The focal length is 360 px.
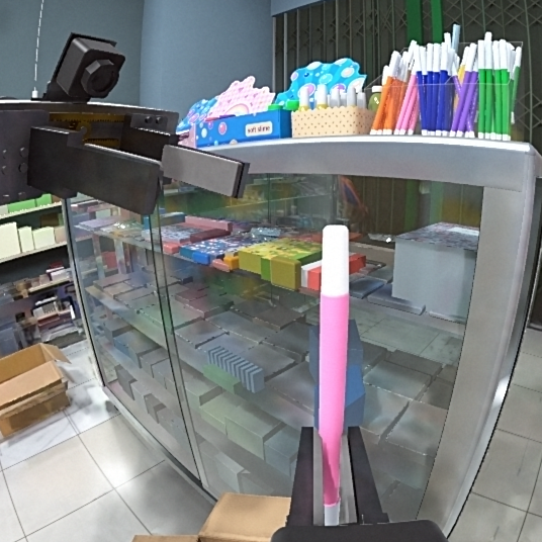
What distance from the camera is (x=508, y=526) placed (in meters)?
0.781

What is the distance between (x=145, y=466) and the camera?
1.211m

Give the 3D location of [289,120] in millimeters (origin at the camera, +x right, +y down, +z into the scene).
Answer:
(27, -259, 593)

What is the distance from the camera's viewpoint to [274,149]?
0.436 meters

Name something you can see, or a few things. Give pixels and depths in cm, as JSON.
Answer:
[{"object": "pink marker", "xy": [333, 284], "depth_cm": 9.8}, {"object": "cardboard box", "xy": [26, 396], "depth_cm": 138.1}]

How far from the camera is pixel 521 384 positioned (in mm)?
1500

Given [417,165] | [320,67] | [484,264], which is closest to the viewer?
[484,264]

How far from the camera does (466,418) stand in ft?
1.072

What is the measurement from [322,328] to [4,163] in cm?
13.6

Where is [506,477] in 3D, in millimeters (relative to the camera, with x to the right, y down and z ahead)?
(847, 755, 978)

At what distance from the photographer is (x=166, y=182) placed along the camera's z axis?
0.168 metres

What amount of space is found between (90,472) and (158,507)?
34.9cm

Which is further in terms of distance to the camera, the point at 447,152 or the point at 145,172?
the point at 447,152

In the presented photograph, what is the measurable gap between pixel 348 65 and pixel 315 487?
899 millimetres

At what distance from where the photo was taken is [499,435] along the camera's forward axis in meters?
1.199

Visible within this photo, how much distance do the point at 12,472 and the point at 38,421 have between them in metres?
0.357

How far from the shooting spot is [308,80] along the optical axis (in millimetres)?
832

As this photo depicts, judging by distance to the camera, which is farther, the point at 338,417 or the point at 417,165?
the point at 417,165
